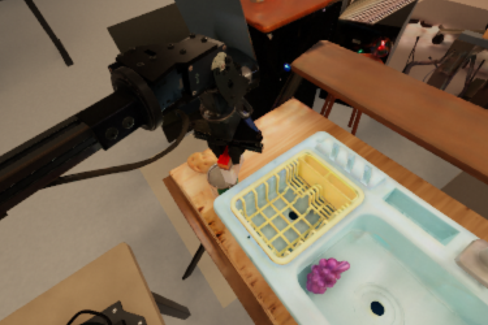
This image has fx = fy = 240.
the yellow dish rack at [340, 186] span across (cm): 13
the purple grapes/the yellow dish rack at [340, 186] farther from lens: yellow dish rack
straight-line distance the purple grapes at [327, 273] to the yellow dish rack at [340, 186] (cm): 14
